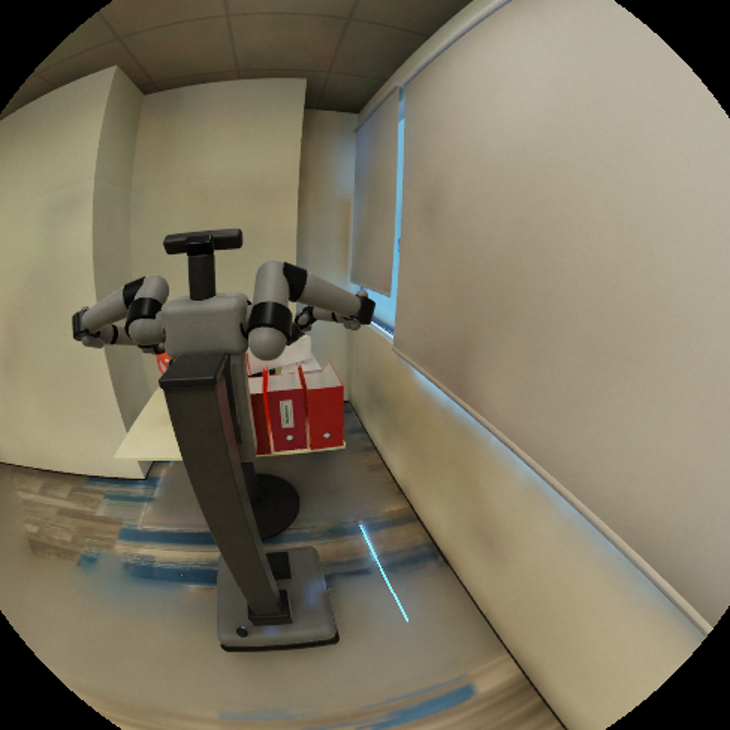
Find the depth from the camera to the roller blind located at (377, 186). 169.5 cm
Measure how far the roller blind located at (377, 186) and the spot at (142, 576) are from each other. 263.0 cm
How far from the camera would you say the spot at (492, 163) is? 79.0 cm
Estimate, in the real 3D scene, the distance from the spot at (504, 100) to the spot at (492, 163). 24.2 cm
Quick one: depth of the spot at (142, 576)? 98.2 cm
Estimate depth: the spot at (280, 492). 173.5 cm
